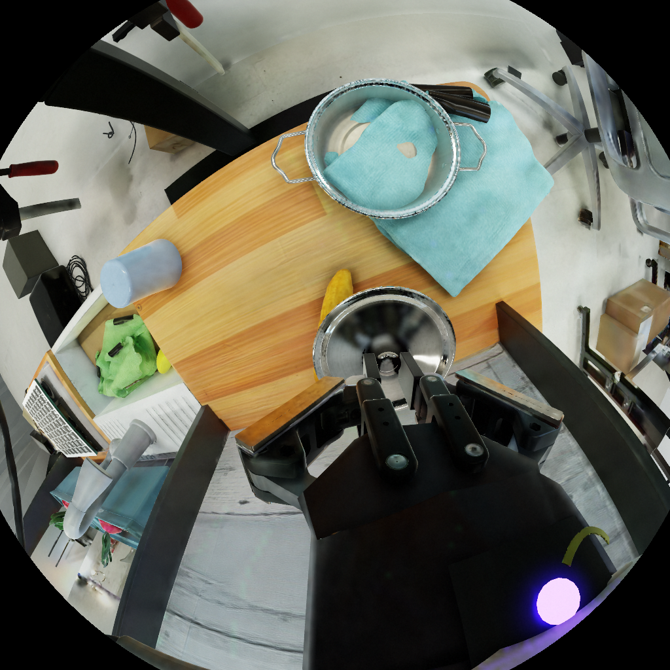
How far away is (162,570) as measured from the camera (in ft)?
0.387

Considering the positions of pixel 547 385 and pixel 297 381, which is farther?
pixel 297 381

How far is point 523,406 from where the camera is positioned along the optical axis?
0.288 ft

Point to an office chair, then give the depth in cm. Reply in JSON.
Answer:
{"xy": [559, 160], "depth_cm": 43.4}

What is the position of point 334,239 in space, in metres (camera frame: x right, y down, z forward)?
(-0.001, -0.074, 0.192)

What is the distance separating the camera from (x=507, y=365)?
7.90 inches

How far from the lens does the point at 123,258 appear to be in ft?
0.466

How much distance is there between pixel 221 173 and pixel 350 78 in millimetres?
712

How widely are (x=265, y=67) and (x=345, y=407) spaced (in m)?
0.943

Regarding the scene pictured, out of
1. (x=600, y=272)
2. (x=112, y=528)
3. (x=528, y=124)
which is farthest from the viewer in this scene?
(x=600, y=272)

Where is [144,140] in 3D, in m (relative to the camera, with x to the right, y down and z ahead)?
(-0.670, -0.684, 0.553)

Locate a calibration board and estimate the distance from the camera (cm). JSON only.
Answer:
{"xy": [50, 412], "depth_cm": 28.4}

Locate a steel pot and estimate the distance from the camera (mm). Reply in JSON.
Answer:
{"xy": [442, 169], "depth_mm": 145}

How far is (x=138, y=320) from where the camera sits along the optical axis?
12.50 inches

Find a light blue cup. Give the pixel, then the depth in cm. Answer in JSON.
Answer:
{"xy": [149, 276], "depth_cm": 16.4}

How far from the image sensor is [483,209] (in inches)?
6.58

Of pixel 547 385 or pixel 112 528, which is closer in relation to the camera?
pixel 547 385

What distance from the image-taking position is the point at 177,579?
12.2 centimetres

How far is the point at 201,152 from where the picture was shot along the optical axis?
600 mm

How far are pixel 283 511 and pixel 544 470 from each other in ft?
0.636

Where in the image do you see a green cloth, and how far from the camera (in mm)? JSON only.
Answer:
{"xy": [139, 354], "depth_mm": 301}

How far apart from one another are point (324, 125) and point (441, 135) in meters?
0.081
